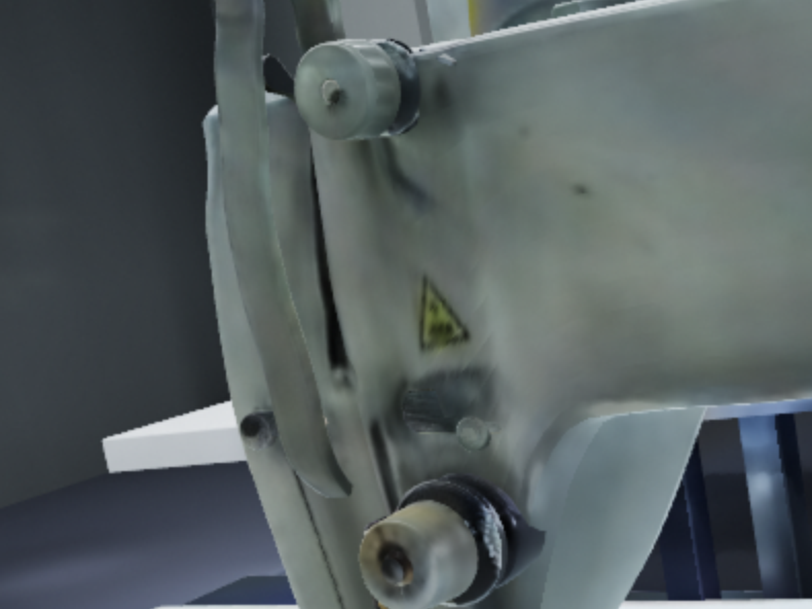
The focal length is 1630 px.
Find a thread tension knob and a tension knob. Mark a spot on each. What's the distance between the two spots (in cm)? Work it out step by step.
Thread tension knob: at (424, 556), depth: about 30.8 cm
Tension knob: at (352, 97), depth: about 29.1 cm
Offset across the image: about 8.3 cm
Depth offset = 30.8 - 29.1 = 1.7 cm
Total distance = sqrt(offset across the image^2 + depth offset^2) = sqrt(8.3^2 + 1.7^2) = 8.5 cm
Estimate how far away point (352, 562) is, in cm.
36.4
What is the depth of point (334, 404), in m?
0.35
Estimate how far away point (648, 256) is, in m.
0.30
